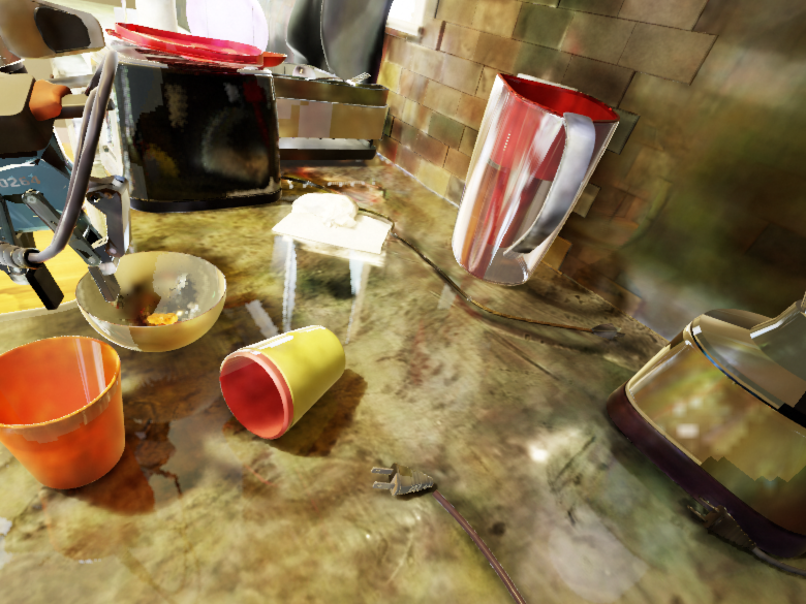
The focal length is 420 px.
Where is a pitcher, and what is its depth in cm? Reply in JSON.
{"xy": [521, 118], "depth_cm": 48.4}
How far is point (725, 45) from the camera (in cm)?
47.2
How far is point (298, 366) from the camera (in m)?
0.322
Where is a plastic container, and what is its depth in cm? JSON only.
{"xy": [67, 417], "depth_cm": 23.4}
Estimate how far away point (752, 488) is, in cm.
34.2
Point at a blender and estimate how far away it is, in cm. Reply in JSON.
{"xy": [779, 424], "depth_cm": 32.2}
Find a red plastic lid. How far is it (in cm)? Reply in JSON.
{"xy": [159, 36], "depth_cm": 59.3}
